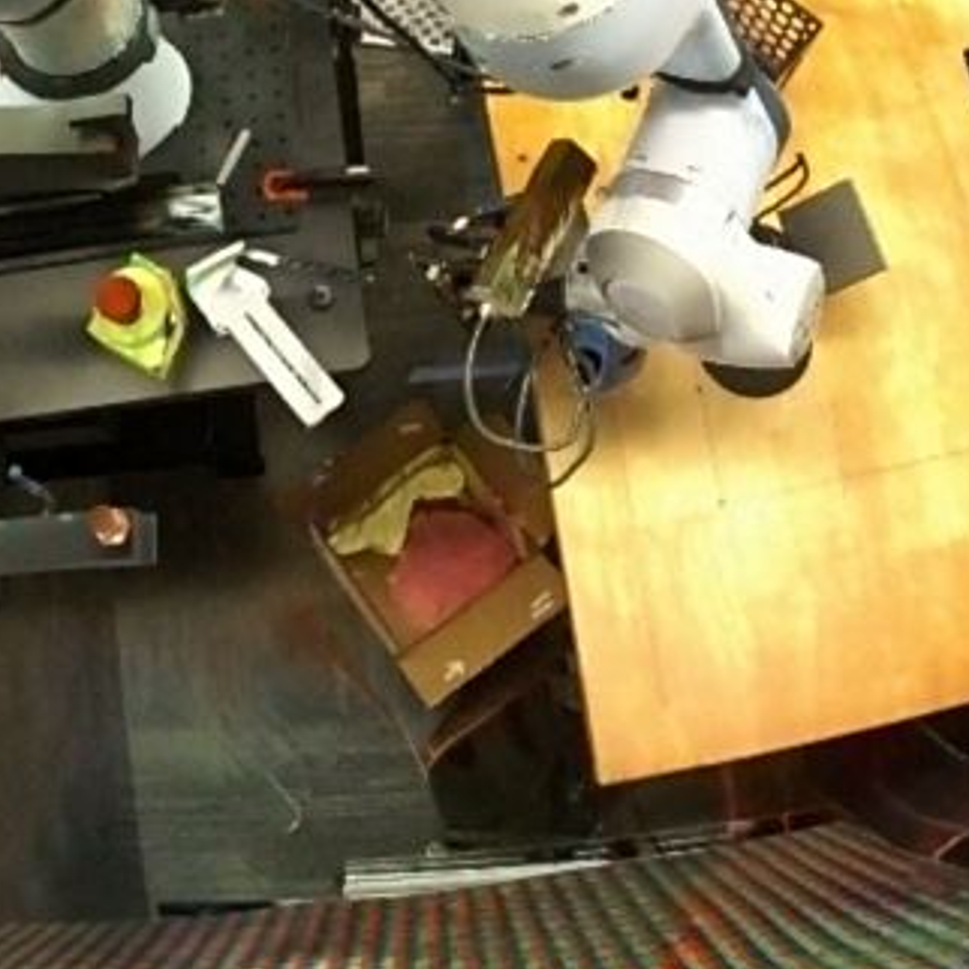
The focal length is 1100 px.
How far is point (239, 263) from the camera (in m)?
0.974
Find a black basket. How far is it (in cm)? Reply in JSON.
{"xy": [774, 76], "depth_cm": 89.0}
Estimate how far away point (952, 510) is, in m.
0.943
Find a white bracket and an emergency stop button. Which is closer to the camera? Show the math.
White bracket: pixel (215, 284), depth ~ 96.2 cm
Emergency stop button: pixel (127, 311), depth ~ 85.7 cm
Comparison: 85.7 < 96.2
Closer to the camera: emergency stop button
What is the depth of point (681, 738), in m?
0.876
